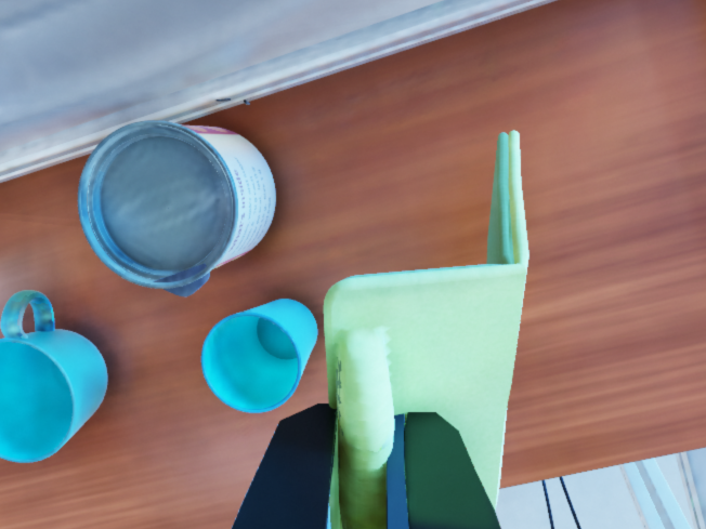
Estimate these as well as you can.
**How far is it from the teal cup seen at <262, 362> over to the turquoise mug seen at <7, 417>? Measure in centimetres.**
12.2 cm

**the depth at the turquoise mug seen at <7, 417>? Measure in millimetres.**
341 mm

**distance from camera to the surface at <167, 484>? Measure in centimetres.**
36.4 cm

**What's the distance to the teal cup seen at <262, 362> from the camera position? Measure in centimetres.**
32.9 cm

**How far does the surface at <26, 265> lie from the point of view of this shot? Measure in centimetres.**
35.9 cm

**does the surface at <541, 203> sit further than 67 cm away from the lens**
No

